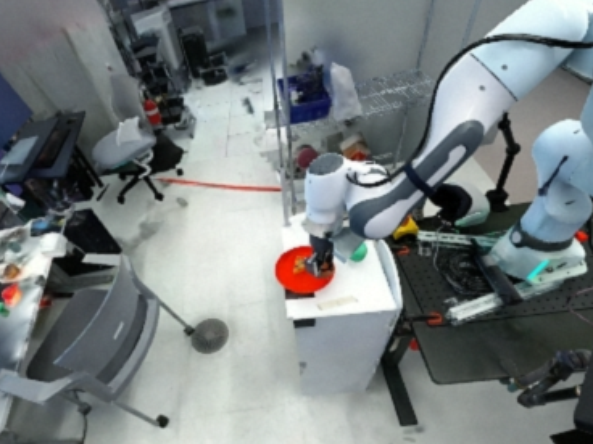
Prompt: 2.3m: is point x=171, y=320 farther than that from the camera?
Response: No.

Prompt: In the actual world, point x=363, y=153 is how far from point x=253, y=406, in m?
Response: 1.66

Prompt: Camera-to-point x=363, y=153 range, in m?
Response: 2.16

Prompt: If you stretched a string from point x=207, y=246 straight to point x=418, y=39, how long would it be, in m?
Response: 1.84

